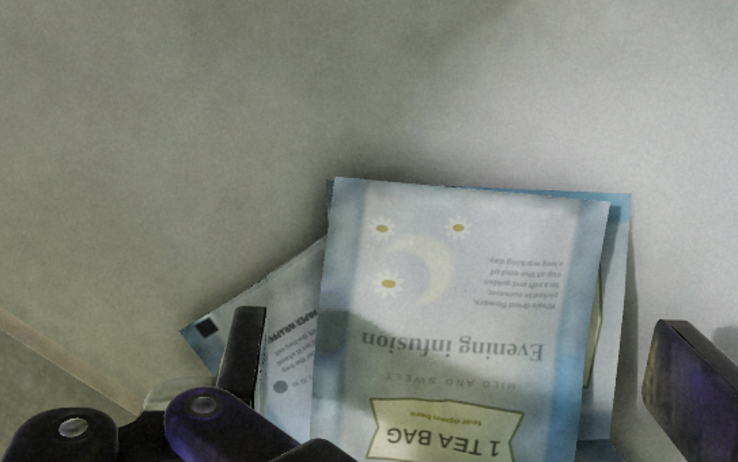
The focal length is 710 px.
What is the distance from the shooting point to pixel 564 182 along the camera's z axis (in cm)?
17.7

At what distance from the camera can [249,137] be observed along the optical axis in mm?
169

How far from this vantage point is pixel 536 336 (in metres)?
0.175

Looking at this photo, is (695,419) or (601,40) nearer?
(695,419)

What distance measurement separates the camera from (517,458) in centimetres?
17.9

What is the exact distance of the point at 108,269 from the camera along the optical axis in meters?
0.178

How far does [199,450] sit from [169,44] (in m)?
0.098

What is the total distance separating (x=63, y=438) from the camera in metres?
0.100

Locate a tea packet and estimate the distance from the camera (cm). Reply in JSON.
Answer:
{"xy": [492, 287], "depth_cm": 17.0}

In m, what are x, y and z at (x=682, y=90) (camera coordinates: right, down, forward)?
(0.075, -0.033, 0.171)

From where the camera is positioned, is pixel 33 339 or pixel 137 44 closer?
pixel 137 44

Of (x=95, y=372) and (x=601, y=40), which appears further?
(x=95, y=372)

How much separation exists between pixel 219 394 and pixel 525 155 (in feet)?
0.322

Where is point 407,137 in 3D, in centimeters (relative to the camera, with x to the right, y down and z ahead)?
(0.9, -2.2, 17.1)

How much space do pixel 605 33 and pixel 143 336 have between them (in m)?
0.137

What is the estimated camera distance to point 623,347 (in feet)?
0.631

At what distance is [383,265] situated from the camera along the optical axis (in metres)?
0.167

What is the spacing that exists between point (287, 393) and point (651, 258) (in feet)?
0.330
